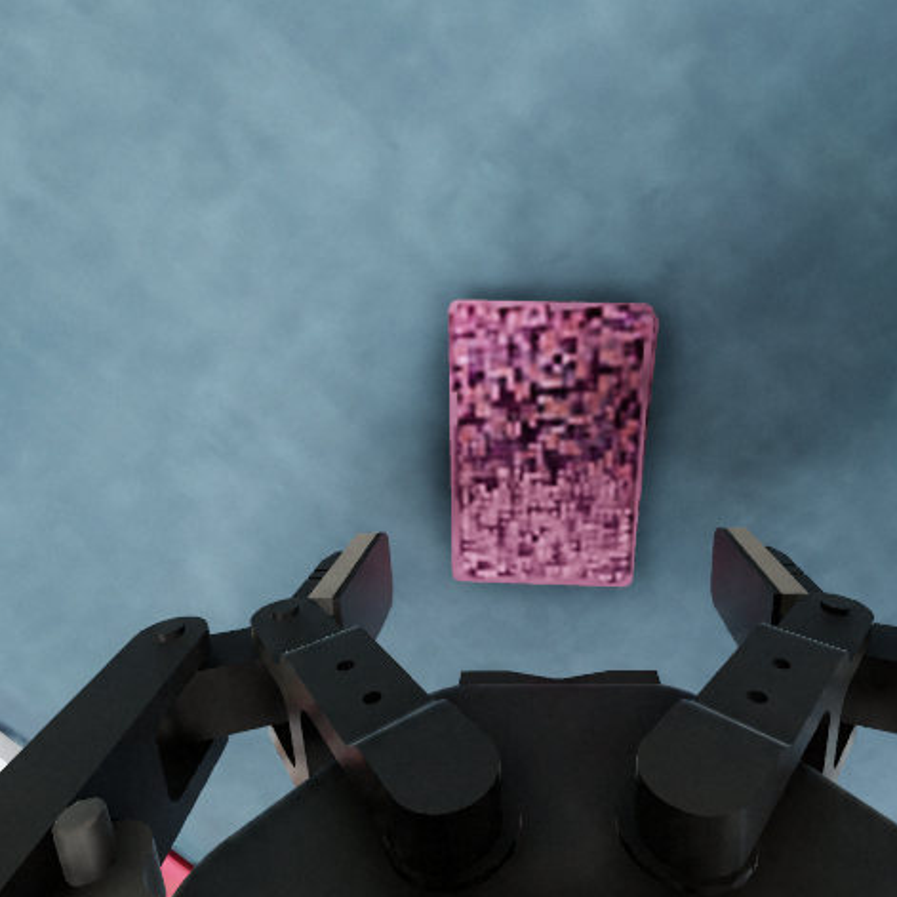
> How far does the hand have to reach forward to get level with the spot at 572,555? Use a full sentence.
The axial distance from the jaws to the spot at 572,555 is 2.6 cm.
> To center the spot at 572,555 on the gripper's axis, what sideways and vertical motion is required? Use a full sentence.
The end effector points straight at the spot at 572,555 after shifting 0.8 cm to the right and 1.2 cm down.
